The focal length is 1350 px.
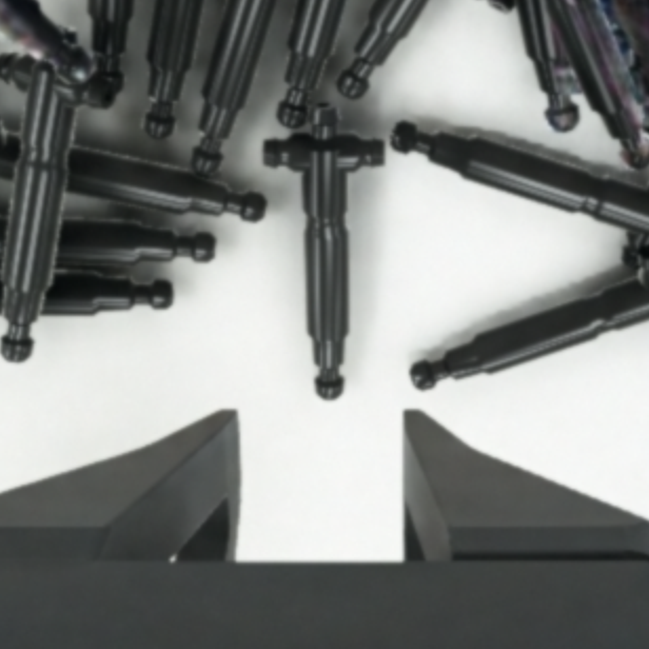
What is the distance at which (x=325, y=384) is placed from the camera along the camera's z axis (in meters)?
0.25

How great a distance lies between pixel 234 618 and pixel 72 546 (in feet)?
0.05

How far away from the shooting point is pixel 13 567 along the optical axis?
11.6cm

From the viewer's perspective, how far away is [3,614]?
0.11m

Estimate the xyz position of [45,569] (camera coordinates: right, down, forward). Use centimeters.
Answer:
(-2.3, 2.0, 11.6)

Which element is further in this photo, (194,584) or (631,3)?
(631,3)

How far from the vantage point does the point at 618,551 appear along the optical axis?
4.55 inches

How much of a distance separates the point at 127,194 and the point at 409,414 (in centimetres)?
7.3

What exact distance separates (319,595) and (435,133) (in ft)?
0.43

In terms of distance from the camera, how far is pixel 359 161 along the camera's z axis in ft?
0.75

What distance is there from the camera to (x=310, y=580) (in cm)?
11.4

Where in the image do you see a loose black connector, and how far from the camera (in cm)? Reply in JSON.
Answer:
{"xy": [323, 186], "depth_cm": 22.9}

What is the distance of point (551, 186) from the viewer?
22.9 centimetres

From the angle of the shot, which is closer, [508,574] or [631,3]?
[508,574]

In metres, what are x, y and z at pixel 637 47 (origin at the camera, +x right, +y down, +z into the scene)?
(0.051, -0.045, 0.216)

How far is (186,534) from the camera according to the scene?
15.5cm

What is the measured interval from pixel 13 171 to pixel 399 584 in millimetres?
138
